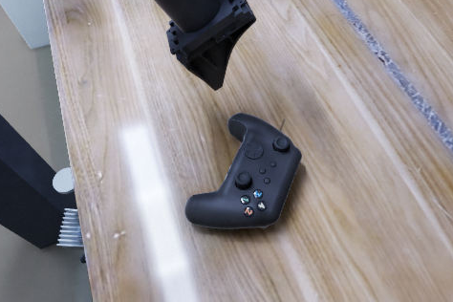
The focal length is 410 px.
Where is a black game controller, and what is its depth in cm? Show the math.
Location: (269, 168)
Opposite edges: (223, 228), (274, 127)
Size in pixels = √((274 - 223)² + (228 - 127)²) = 113 px
Physical size ≈ 13.6 cm
Depth = focal length · physical size / size in pixels = 410 · 13.6 / 113 = 49.3 cm
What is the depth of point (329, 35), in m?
0.653
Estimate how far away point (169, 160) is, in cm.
53.2
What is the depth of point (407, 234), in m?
0.479
